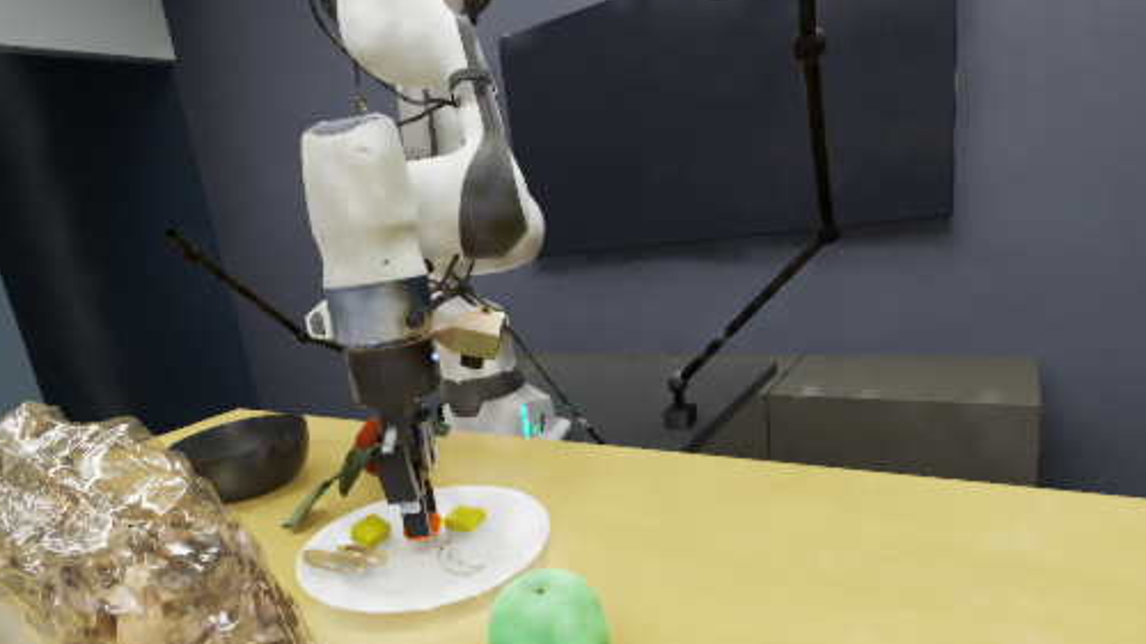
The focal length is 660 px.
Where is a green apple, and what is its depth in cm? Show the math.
Pixel: (551, 633)
Endpoints: (485, 638), (611, 638)
Apparent size = 611 - 485 = 126 px
Actual size ≈ 7.4 cm
Distance = focal length · actual size / apparent size = 660 · 7.4 / 126 = 38.8 cm
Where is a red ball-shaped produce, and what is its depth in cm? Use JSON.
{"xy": [367, 436], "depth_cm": 76.1}
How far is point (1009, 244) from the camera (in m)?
1.76
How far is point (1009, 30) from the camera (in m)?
1.64
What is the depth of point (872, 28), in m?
1.75
